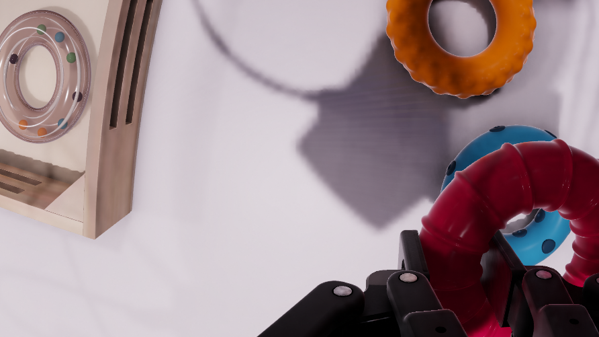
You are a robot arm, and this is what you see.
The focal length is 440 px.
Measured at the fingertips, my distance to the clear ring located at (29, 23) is 27 cm.
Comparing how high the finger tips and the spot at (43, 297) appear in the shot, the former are higher.
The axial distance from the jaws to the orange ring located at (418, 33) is 8 cm.
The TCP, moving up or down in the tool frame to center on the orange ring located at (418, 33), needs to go 8 cm up.
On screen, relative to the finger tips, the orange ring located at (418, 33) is higher.
